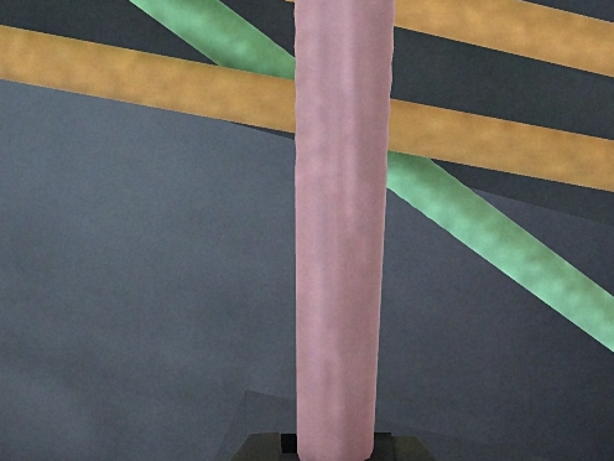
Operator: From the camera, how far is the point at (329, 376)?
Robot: About 106 millimeters.
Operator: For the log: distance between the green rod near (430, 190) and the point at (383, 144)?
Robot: About 90 millimeters.
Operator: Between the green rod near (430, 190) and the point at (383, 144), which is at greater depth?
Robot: The green rod near (430, 190).
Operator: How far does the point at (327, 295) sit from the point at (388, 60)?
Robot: About 19 millimeters.
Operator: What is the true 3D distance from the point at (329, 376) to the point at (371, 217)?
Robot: About 15 millimeters.
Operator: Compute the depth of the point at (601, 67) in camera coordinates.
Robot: About 169 millimeters.
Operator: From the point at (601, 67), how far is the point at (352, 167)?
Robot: About 84 millimeters.
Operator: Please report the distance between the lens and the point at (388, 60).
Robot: About 88 millimeters.
